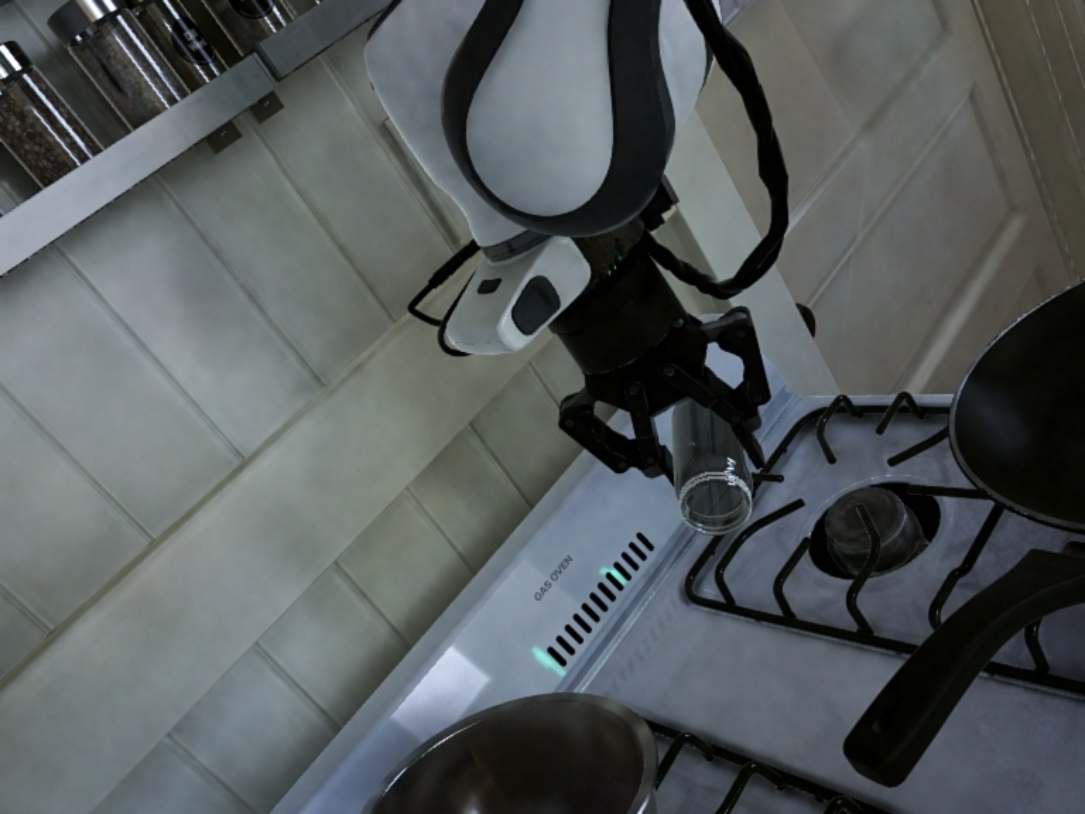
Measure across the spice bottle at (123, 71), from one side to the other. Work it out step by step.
Physical size ≈ 4.3 cm
Edges: (99, 90), (156, 47)
Size in pixels = sqrt((156 - 99)^2 + (90 - 47)^2) = 71 px
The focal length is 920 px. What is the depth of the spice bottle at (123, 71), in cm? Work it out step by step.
Distance from the camera = focal length * physical size / size in pixels = 920 * 4.3 / 71 = 55.7 cm
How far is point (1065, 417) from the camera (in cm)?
61.1
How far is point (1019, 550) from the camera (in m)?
0.620
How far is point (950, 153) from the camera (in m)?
1.507
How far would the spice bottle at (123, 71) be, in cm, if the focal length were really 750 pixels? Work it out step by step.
Distance from the camera = focal length * physical size / size in pixels = 750 * 4.3 / 71 = 45.4 cm
